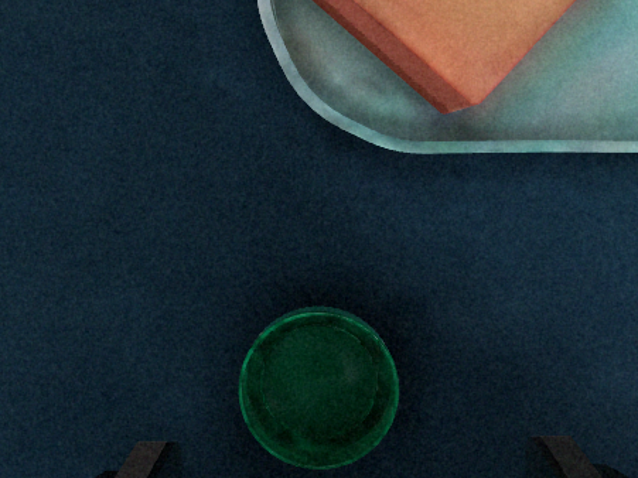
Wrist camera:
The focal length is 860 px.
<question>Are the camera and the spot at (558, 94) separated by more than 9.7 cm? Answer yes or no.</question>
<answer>Yes.</answer>
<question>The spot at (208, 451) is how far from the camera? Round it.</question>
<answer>Roughly 22 cm.</answer>
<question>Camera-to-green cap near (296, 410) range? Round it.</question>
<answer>Roughly 22 cm.</answer>
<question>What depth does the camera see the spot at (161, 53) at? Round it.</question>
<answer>Roughly 21 cm.</answer>
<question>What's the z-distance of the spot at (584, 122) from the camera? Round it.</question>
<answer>Roughly 21 cm.</answer>
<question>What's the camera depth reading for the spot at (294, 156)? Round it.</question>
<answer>Roughly 21 cm.</answer>
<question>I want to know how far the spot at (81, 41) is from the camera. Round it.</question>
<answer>Roughly 21 cm.</answer>
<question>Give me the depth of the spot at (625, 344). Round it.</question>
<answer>Roughly 22 cm.</answer>
